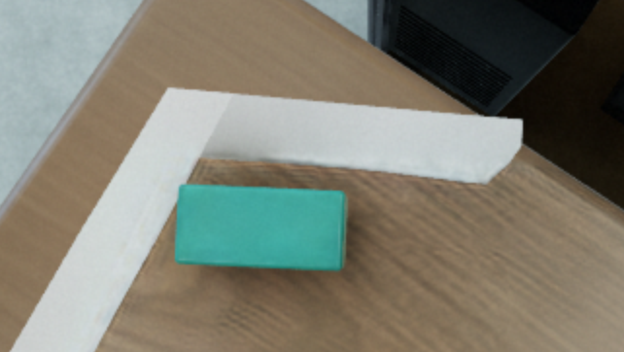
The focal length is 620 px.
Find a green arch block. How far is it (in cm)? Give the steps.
Pixel: (265, 216)
Edges: (176, 223), (345, 231)
Apparent span = sqrt((345 - 176)^2 + (231 - 223)^2) = 169 px
Physical span: about 6.0 cm
Distance = focal length * physical span / apparent span = 620 * 6.0 / 169 = 22.0 cm
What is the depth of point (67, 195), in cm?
25.0
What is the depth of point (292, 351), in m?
0.248
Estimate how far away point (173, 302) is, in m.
0.248
